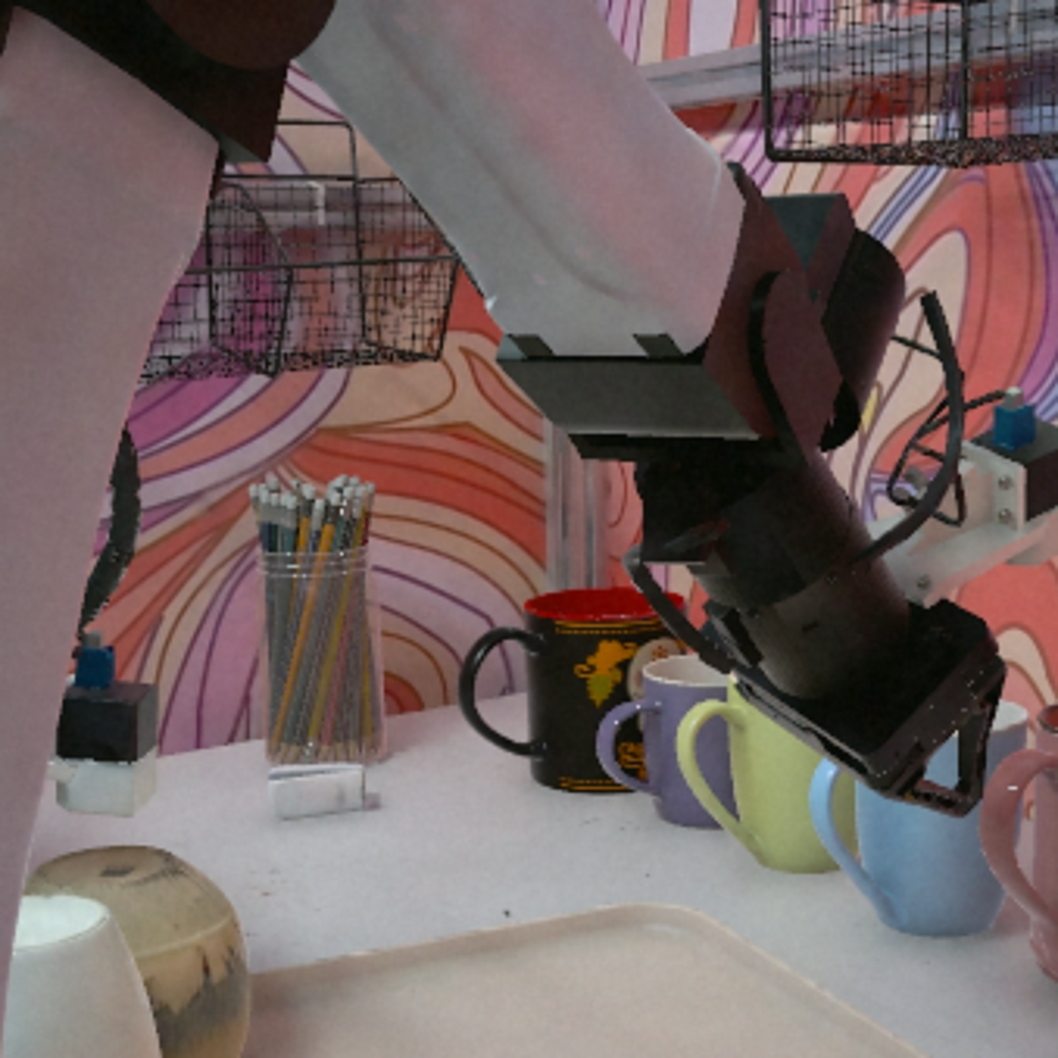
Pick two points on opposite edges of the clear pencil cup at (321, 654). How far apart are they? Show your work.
Real size ~ 7.9 cm
Opposite edges: (259, 658), (380, 651)
Size in the image = sqrt((380 - 259)**2 + (658 - 651)**2) = 121 px
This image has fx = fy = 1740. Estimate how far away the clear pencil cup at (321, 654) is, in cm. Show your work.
Depth = focal length * real size / size in the image = 1740 * 7.9 / 121 = 113.6 cm
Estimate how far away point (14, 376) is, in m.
0.270
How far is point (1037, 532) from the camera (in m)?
0.640
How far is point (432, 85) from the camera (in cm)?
38.0
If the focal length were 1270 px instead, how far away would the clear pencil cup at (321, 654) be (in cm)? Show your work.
Depth = focal length * real size / size in the image = 1270 * 7.9 / 121 = 82.9 cm
